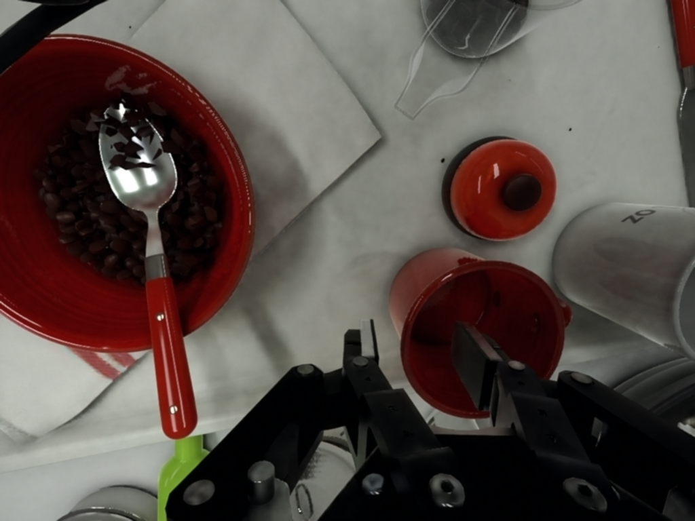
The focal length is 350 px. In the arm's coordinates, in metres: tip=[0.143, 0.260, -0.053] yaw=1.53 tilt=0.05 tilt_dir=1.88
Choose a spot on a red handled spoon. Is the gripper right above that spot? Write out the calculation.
Red handled spoon: at (172, 386)
Spot straight below the gripper: (403, 324)
Error right in the picture: about -0.121 m
Error up in the picture: about -0.035 m
Picture right, in the arm's axes = (cos(yaw), sin(yaw)) = (cos(1.53), sin(1.53)) = (0.041, 0.999)
Picture up, in the arm's axes = (-sin(yaw), cos(yaw)) = (-0.999, 0.041)
Move = error right * picture right + error up * picture up = -0.121 * (0.041, 0.999) + (-0.035) * (-0.999, 0.041) = (0.030, -0.122) m
Target = tip + move = (0.143, 0.260) + (0.030, -0.122) = (0.173, 0.138) m
Distance to move = sqrt(0.030^2 + (-0.122)^2) = 0.126 m
Lined up (within 0.02 m)? 0.126 >= 0.02, so no
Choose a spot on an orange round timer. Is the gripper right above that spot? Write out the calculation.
Orange round timer: at (518, 183)
Spot straight below the gripper: (403, 324)
Error right in the picture: about 0.069 m
Error up in the picture: about 0.075 m
Picture right, in the arm's axes = (cos(yaw), sin(yaw)) = (cos(1.53), sin(1.53)) = (0.041, 0.999)
Picture up, in the arm's axes = (-sin(yaw), cos(yaw)) = (-0.999, 0.041)
Move = error right * picture right + error up * picture up = 0.069 * (0.041, 0.999) + 0.075 * (-0.999, 0.041) = (-0.072, 0.072) m
Target = tip + move = (0.143, 0.260) + (-0.072, 0.072) = (0.071, 0.332) m
Distance to move = sqrt((-0.072)^2 + 0.072^2) = 0.102 m
Lined up (within 0.02 m)? 0.102 >= 0.02, so no
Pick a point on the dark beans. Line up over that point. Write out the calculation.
Dark beans: at (185, 212)
Spot straight below the gripper: (403, 324)
Error right in the picture: about -0.136 m
Error up in the picture: about 0.049 m
Picture right, in the arm's axes = (cos(yaw), sin(yaw)) = (cos(1.53), sin(1.53)) = (0.041, 0.999)
Picture up, in the arm's axes = (-sin(yaw), cos(yaw)) = (-0.999, 0.041)
Move = error right * picture right + error up * picture up = -0.136 * (0.041, 0.999) + 0.049 * (-0.999, 0.041) = (-0.055, -0.134) m
Target = tip + move = (0.143, 0.260) + (-0.055, -0.134) = (0.088, 0.126) m
Distance to move = sqrt((-0.055)^2 + (-0.134)^2) = 0.145 m
Lined up before the move (within 0.02 m)? 0.145 >= 0.02, so no
